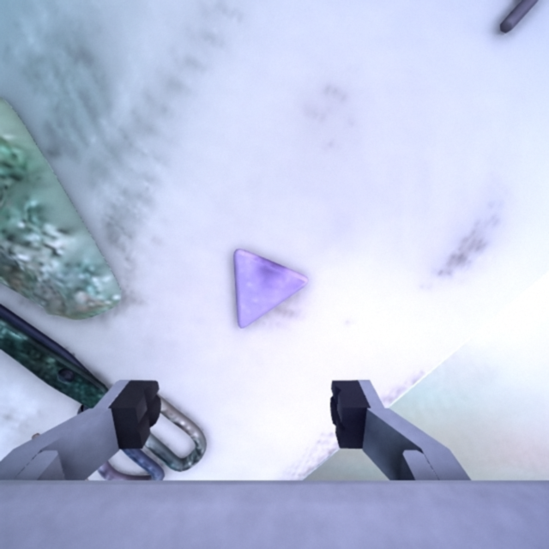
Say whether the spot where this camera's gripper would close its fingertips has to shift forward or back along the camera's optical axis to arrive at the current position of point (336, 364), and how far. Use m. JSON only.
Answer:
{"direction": "forward", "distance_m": 0.100}

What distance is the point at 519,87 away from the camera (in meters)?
0.165

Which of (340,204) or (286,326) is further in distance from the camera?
(286,326)

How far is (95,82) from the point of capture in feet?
0.509

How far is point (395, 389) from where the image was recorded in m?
0.220

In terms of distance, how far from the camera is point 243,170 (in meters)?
0.171

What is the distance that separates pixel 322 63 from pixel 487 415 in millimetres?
469

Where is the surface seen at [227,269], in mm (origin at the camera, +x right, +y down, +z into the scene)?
(-33, -3, 188)

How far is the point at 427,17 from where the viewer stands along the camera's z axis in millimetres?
154

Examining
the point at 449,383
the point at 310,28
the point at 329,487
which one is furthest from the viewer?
the point at 449,383

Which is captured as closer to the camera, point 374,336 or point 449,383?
point 374,336

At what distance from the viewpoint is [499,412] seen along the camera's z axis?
14.58 inches

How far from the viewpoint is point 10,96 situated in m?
0.155

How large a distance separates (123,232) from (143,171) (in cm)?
4.2

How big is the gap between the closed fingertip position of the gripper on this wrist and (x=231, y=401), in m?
0.120

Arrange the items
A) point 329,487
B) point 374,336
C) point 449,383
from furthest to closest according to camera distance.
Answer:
1. point 449,383
2. point 374,336
3. point 329,487

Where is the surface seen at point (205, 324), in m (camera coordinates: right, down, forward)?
(-0.051, 0.037, 0.198)

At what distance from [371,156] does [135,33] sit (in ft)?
0.505

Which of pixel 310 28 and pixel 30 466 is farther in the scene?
pixel 310 28

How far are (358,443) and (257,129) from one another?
170 millimetres

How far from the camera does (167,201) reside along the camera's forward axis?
174 mm

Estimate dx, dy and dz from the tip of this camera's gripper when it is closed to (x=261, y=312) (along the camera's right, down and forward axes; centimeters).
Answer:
(0.2, -2.1, 8.1)

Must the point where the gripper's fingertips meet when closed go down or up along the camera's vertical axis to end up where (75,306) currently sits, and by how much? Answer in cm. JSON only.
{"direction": "up", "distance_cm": 2.7}

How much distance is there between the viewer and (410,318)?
0.204m

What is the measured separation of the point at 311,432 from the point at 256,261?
158 millimetres

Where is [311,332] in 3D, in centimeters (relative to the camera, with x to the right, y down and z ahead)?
(2.8, 4.4, 20.3)

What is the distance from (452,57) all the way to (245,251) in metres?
0.171
